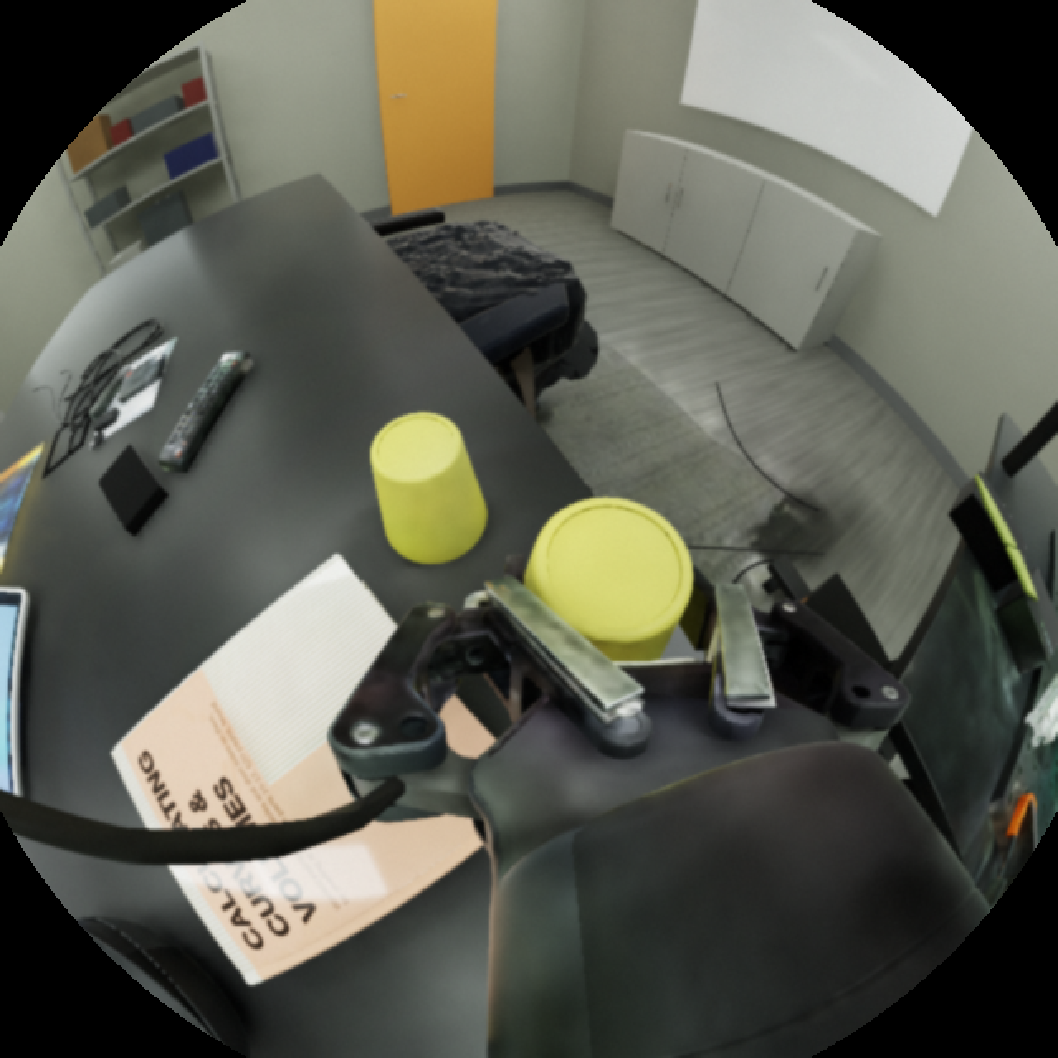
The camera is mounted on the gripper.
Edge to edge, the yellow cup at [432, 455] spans 6.3 centimeters.
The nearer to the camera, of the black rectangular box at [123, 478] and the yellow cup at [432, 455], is the yellow cup.
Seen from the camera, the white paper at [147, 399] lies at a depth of 37.6 centimeters.
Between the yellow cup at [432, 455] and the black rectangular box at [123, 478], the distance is 39.0 centimeters.
